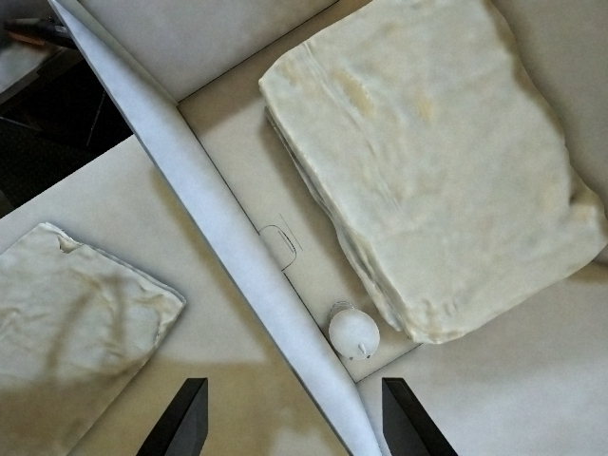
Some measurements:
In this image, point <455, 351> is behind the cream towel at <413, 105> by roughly 5.7 cm.
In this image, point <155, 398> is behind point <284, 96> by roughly 7.8 cm.
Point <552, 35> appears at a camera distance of 20.0 cm.
